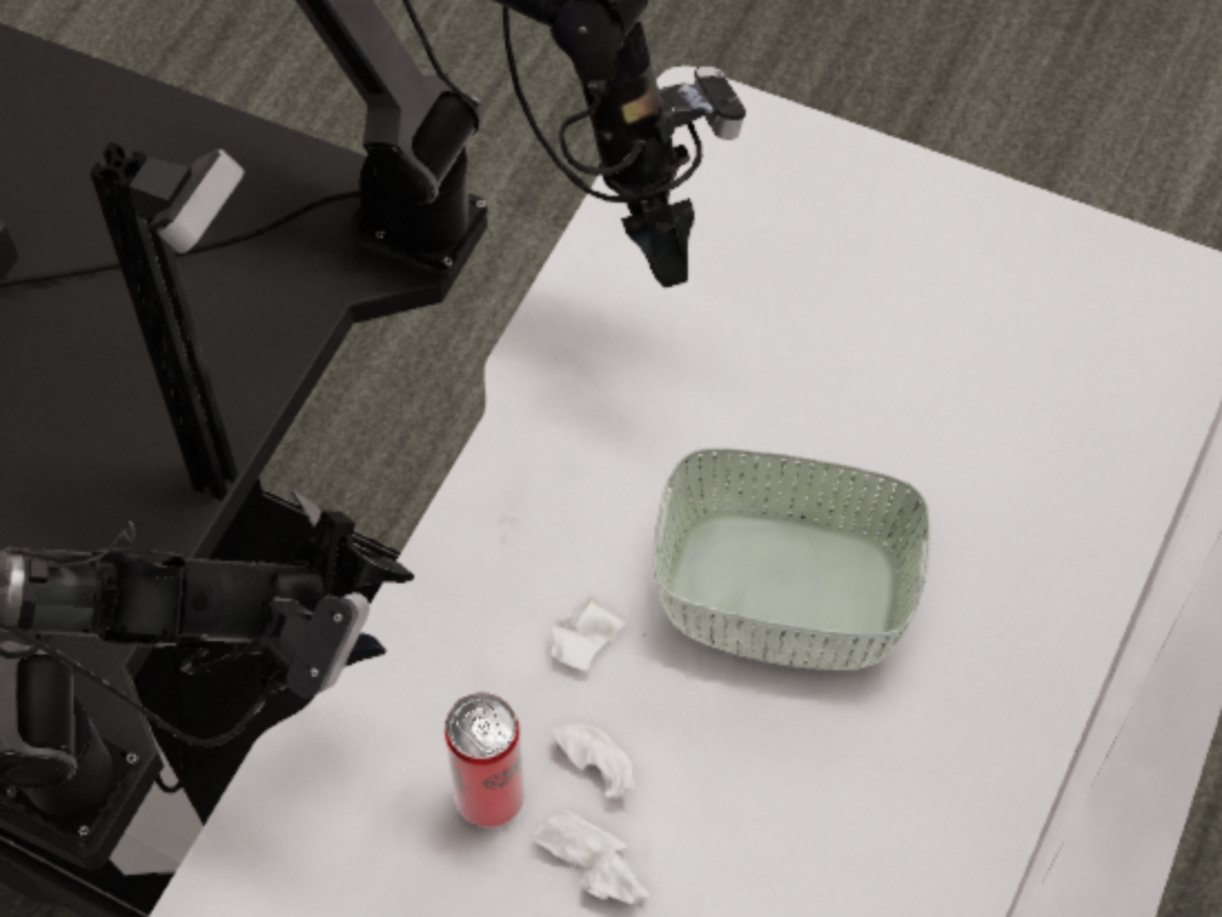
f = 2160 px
Q: Can I get the width of the green basket?
A: 0.22 metres
Q: depth from camera for the green basket
A: 1.80 metres
Q: I want to know how far the red soda can at (470, 753) is from the camera.
A: 1.61 metres
